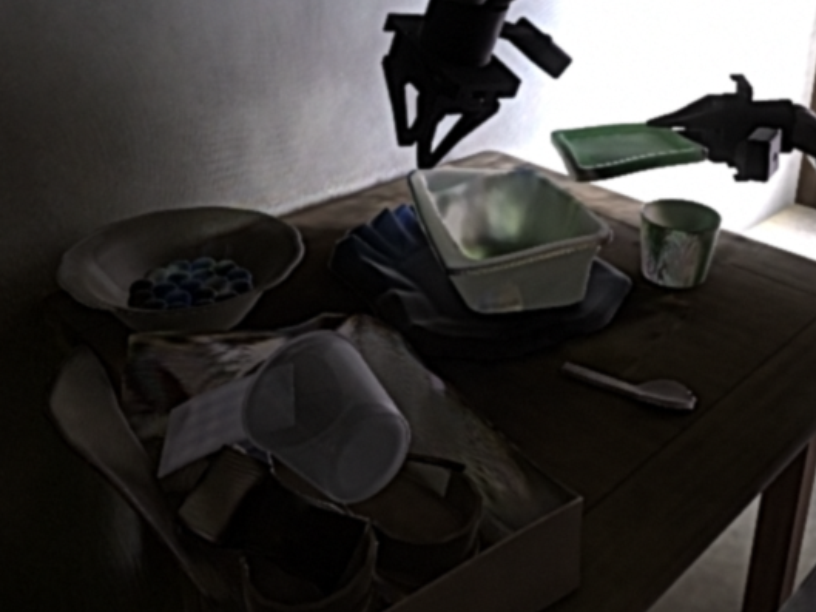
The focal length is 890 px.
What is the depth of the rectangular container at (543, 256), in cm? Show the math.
Actual size ≈ 16.4 cm
Opposite edges: (427, 240), (612, 240)
Apparent size = 612 − 427 = 185 px
Depth = focal length × actual size / apparent size = 890 × 16.4 / 185 = 78.9 cm
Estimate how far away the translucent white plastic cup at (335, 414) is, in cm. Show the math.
Actual size ≈ 10.3 cm
Opposite edges: (262, 364), (402, 461)
Apparent size = √((402 − 262)² + (461 − 364)²) = 170 px
Depth = focal length × actual size / apparent size = 890 × 10.3 / 170 = 53.9 cm
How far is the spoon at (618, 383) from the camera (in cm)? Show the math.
Actual size ≈ 10.8 cm
Opposite edges: (561, 372), (695, 399)
Apparent size = √((695 − 561)² + (399 − 372)²) = 137 px
Depth = focal length × actual size / apparent size = 890 × 10.8 / 137 = 70.2 cm
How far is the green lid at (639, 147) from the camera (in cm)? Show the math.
Actual size ≈ 13.7 cm
Opposite edges: (560, 157), (694, 141)
Apparent size = √((694 − 560)² + (157 − 141)²) = 135 px
Depth = focal length × actual size / apparent size = 890 × 13.7 / 135 = 90.3 cm
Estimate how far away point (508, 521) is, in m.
0.564
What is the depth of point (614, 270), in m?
0.892
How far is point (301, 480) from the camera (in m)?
0.559
